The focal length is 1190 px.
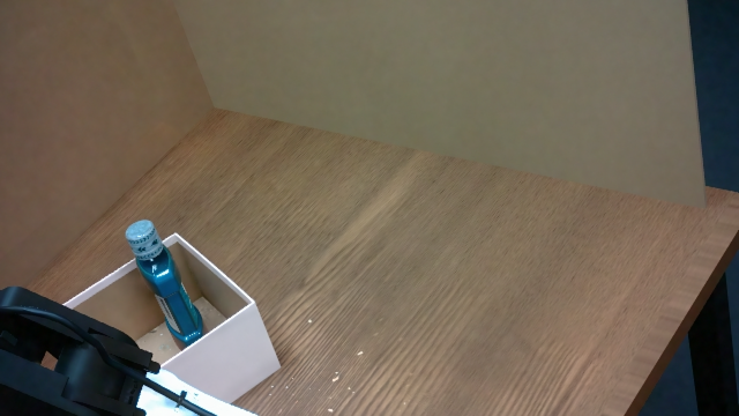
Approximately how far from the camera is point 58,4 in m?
1.525

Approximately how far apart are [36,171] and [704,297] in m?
0.848

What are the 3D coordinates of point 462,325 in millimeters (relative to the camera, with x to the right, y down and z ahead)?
(102, 128, 1305)

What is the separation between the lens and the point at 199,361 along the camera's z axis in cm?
125.0

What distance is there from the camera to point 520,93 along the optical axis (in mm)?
1402

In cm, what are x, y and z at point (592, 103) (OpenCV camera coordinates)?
(25.2, -11.8, 134.6)

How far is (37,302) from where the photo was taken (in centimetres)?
91.0

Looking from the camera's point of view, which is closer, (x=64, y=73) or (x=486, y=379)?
(x=486, y=379)

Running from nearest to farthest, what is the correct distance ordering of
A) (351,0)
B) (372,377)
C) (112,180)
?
(372,377), (351,0), (112,180)

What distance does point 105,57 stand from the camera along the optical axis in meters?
1.605

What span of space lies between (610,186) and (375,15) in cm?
35.2

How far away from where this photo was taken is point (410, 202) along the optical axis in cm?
149.5

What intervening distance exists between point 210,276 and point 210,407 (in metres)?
0.450

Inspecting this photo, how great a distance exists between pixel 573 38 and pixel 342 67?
14.41 inches

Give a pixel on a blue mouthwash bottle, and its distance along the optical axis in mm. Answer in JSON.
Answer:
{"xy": [172, 305], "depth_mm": 1318}

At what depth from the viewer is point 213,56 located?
1713mm

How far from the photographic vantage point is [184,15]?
5.551 ft

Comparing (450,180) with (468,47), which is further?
(450,180)
